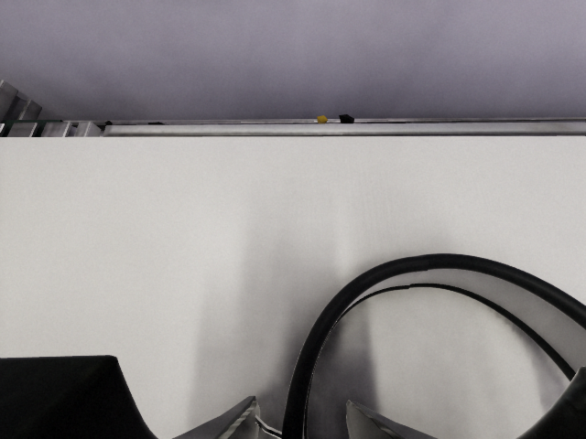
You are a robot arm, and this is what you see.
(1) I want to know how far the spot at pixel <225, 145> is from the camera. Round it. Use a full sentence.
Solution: Measured from the camera, the spot at pixel <225, 145> is 17 centimeters away.
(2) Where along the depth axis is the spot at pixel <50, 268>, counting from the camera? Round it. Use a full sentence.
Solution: Along the camera's viewing axis, the spot at pixel <50, 268> is 14 centimeters out.
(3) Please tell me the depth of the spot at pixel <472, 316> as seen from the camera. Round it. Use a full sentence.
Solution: From the viewpoint of this photo, the spot at pixel <472, 316> is 13 centimeters away.
